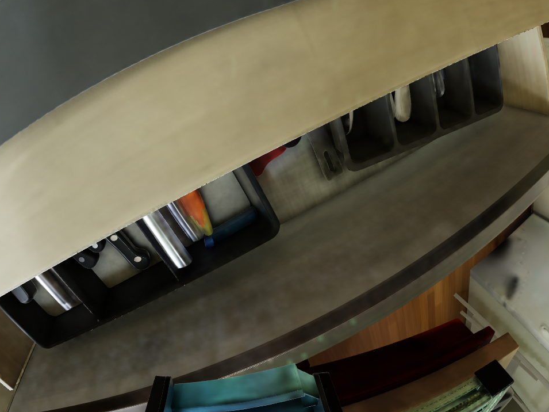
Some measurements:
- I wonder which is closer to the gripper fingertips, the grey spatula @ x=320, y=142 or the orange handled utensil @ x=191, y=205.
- the orange handled utensil
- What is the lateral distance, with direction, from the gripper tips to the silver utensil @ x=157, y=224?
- 6.9 cm to the left
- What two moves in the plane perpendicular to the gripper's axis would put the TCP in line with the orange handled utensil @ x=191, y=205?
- 4.2 cm to the left, then 3.1 cm up
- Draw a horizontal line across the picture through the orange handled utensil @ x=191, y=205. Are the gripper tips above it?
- no
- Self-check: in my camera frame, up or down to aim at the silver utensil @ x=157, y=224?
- up
